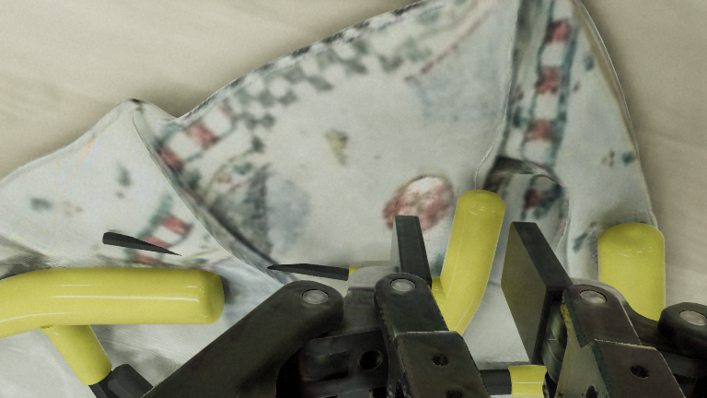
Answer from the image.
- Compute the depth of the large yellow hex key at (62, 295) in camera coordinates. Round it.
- 21 cm
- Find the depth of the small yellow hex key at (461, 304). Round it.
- 20 cm
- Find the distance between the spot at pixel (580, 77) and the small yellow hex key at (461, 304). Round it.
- 8 cm
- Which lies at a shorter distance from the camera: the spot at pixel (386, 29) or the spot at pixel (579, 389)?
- The spot at pixel (579, 389)
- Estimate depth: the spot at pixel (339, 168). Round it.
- 18 cm
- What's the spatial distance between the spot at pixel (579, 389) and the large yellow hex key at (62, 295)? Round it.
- 17 cm
